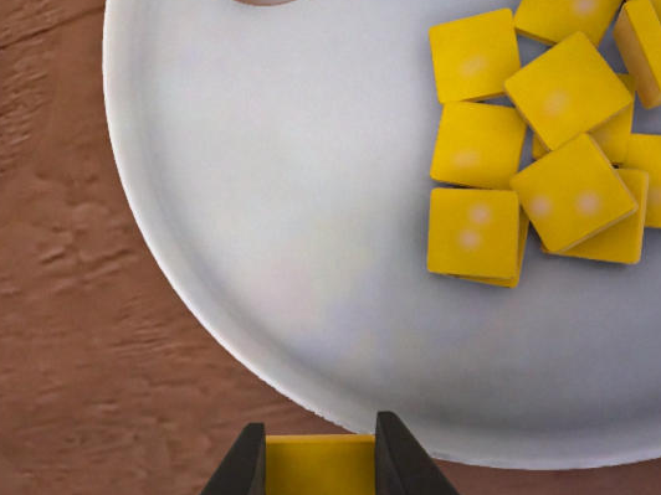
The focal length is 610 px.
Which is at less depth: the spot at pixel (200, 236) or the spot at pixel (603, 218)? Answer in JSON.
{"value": "spot at pixel (603, 218)"}
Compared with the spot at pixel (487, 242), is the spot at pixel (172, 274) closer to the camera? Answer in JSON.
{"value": false}
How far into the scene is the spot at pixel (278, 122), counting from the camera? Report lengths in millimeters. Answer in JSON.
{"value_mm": 188}
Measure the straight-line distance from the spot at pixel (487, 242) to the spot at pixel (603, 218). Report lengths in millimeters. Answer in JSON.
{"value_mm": 28}
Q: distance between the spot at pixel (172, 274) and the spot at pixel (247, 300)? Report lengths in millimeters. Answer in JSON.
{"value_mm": 25}
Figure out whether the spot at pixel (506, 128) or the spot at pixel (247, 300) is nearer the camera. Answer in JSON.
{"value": "spot at pixel (506, 128)"}
